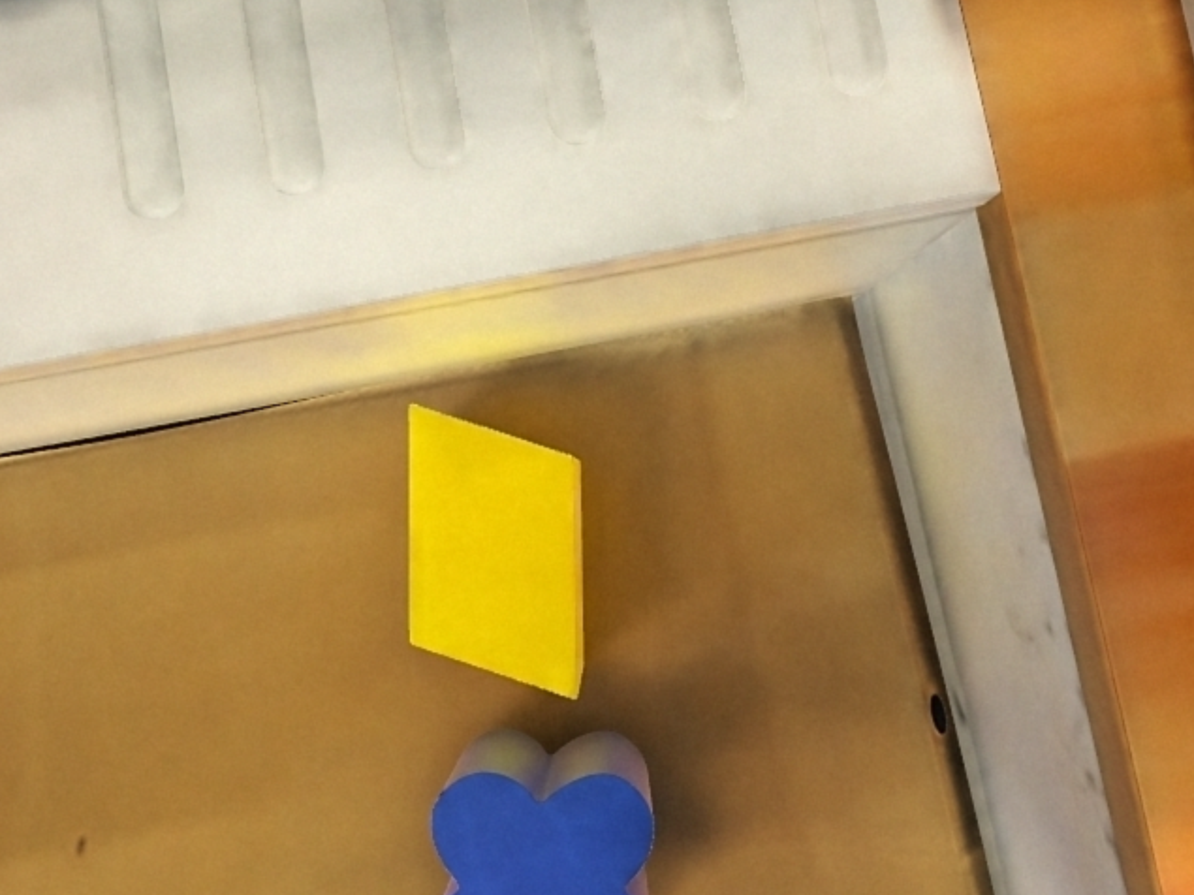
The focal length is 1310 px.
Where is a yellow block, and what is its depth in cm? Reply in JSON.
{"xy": [463, 540], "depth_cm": 21.3}
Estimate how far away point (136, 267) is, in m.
0.166
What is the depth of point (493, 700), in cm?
24.6
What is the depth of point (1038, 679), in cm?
19.0
